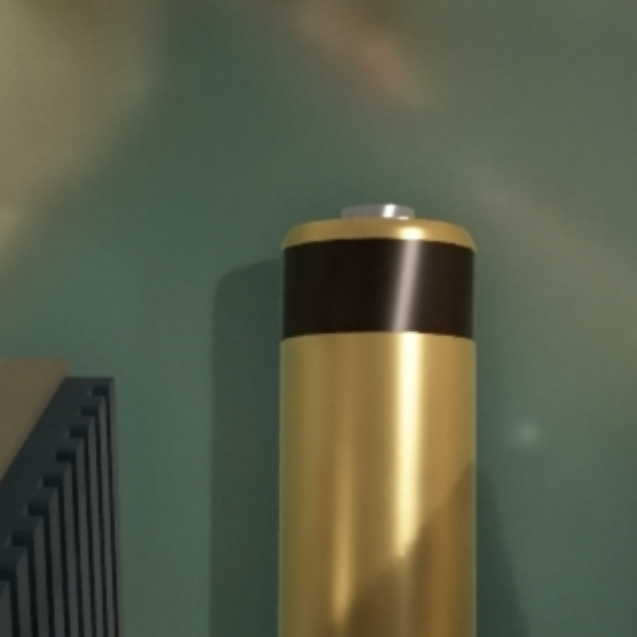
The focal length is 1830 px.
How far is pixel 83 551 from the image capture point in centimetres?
9.9

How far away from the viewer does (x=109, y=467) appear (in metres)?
0.110

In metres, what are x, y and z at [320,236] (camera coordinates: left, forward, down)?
(0.000, 0.127, -0.006)

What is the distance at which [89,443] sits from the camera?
10.2 centimetres

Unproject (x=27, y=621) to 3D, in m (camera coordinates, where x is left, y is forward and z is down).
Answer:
(0.013, 0.083, 0.014)

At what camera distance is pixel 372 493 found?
0.123m

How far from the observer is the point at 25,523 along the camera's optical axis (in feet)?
0.282

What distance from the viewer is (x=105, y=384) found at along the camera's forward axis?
11.0 centimetres

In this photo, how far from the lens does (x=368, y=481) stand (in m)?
0.124

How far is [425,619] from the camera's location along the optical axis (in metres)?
0.123

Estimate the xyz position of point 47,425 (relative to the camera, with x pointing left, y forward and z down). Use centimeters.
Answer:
(1.5, 10.2, 0.6)

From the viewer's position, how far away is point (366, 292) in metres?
0.125
